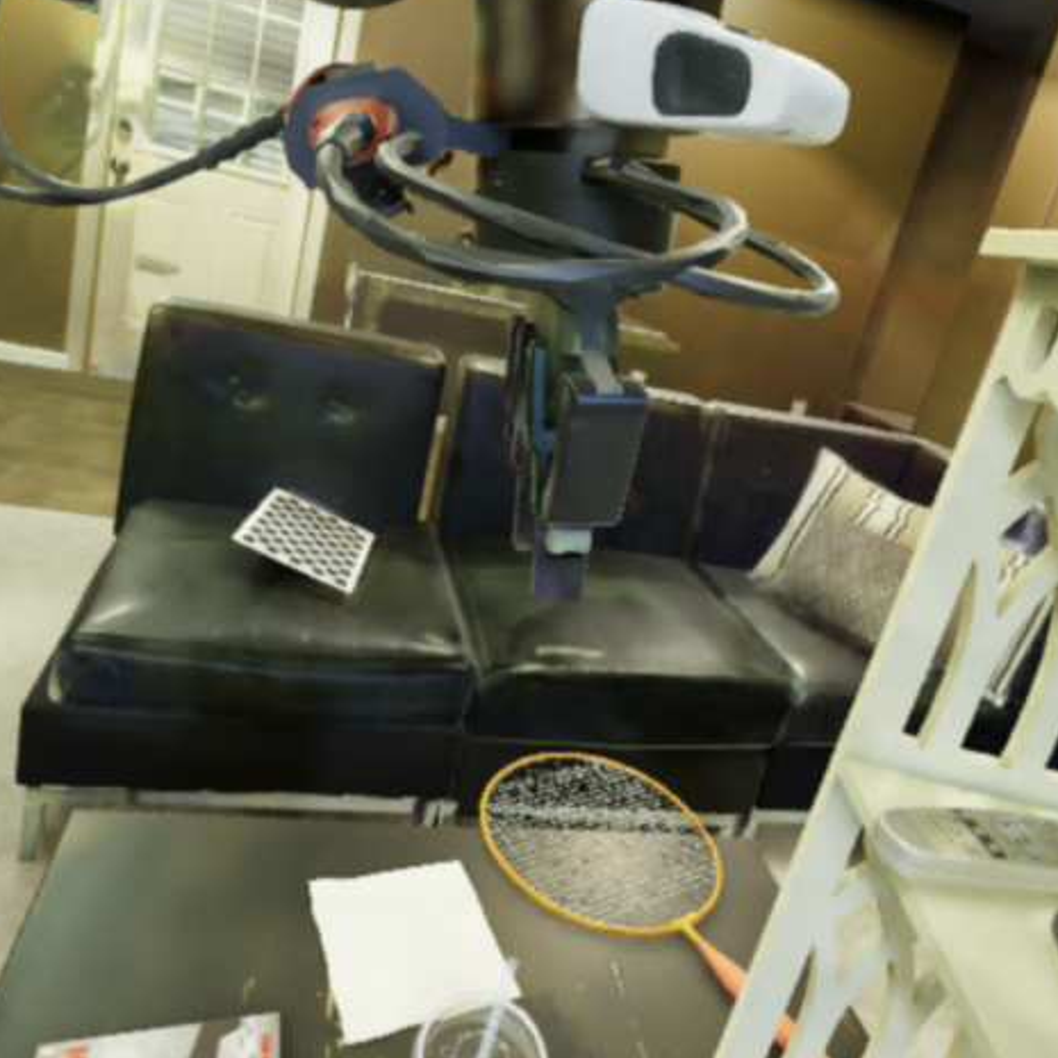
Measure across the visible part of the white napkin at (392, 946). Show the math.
Physical size ≈ 16.3 cm
Edges: (327, 963), (486, 923)
Size in the image = sqrt((486 - 327)^2 + (963 - 923)^2) = 164 px
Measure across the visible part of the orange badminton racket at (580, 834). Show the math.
Physical size ≈ 29.6 cm
Edges: (484, 789), (716, 898)
Size in the image = sqrt((716 - 484)^2 + (898 - 789)^2) = 256 px
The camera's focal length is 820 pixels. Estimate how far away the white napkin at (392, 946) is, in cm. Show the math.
Distance = focal length * physical size / size in the image = 820 * 16.3 / 164 = 81.5 cm
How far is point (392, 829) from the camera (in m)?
0.926
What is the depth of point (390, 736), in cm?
129.5
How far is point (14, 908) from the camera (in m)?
1.156
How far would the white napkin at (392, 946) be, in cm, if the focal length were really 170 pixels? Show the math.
Distance = focal length * physical size / size in the image = 170 * 16.3 / 164 = 16.9 cm
